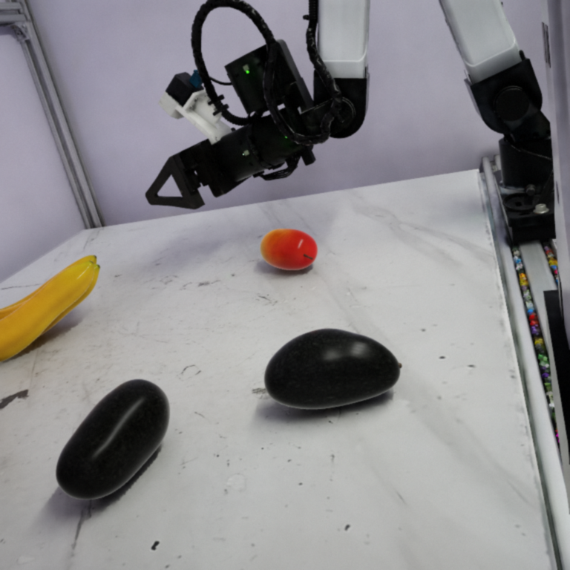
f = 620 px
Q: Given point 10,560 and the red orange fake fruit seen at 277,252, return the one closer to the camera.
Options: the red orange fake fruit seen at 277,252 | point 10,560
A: point 10,560
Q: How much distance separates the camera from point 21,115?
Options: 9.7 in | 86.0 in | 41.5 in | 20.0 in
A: 41.5 in
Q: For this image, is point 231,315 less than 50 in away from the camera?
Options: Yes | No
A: Yes
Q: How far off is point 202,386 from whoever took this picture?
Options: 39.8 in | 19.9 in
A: 19.9 in
